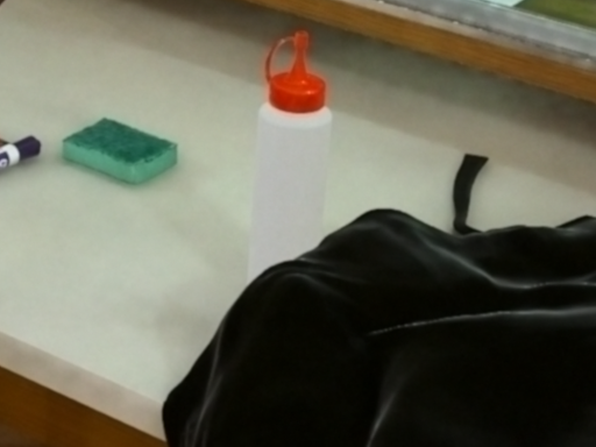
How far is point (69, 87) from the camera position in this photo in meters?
1.716

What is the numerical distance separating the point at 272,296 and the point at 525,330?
17.4cm

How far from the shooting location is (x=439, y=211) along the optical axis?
60.89 inches

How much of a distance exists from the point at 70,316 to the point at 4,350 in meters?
0.056

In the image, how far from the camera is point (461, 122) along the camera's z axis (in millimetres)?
1710

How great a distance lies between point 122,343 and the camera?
1322 millimetres

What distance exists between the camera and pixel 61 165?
156.9cm

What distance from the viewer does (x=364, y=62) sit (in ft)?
5.978

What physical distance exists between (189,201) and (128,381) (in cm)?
28.0

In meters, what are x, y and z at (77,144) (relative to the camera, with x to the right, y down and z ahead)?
(-0.187, -0.067, 1.565)

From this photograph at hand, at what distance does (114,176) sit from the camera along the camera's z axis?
155.3 cm

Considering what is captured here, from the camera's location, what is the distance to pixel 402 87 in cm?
177.2

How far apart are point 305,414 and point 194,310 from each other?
220mm

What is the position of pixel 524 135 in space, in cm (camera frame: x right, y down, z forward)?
(20.5, -8.0, 169.4)
